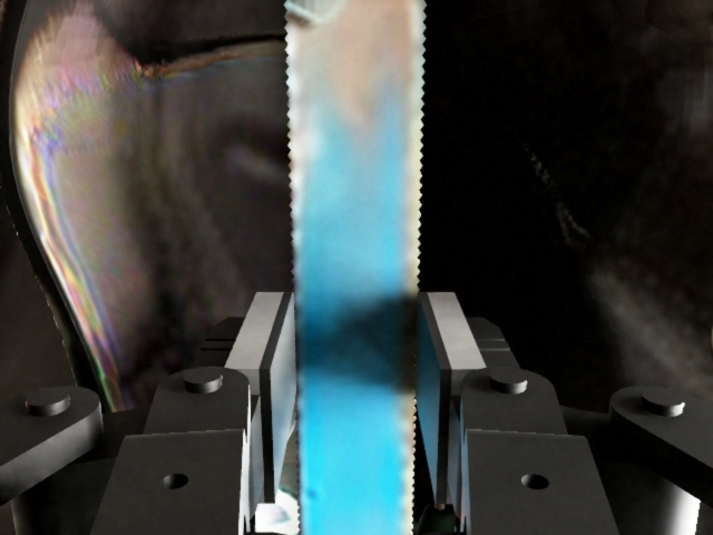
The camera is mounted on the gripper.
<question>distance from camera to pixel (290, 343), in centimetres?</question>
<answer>I'd estimate 13.3 centimetres.</answer>
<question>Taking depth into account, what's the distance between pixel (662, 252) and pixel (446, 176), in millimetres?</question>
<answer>My estimate is 55 millimetres.</answer>
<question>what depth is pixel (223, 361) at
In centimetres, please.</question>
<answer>The depth is 11.7 centimetres.</answer>
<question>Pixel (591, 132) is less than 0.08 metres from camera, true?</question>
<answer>no</answer>
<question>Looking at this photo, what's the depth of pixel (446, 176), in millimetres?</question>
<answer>I'd estimate 178 millimetres.</answer>
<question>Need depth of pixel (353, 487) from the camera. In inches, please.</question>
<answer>I'd say 6.0 inches.</answer>
